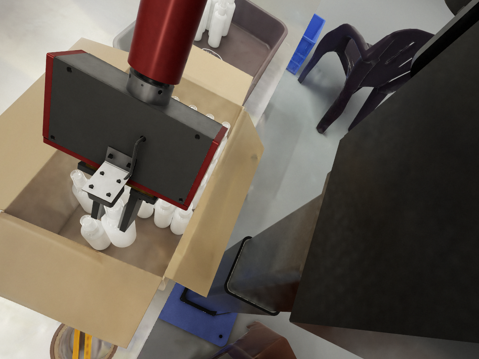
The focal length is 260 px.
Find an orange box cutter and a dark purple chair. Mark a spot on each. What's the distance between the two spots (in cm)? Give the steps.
Orange box cutter: pixel (80, 357), depth ~ 41.9 cm
Dark purple chair: pixel (383, 53), depth ~ 153.7 cm
Gap in the image plane ~ 156.3 cm
Depth gap = 153.7 - 41.9 = 111.8 cm
Total distance = sqrt(gap in the image plane**2 + depth gap**2) = sqrt(156.3**2 + 111.8**2) = 192.2 cm
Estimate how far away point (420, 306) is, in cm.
15.5
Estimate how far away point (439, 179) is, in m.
0.190
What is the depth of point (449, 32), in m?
0.274
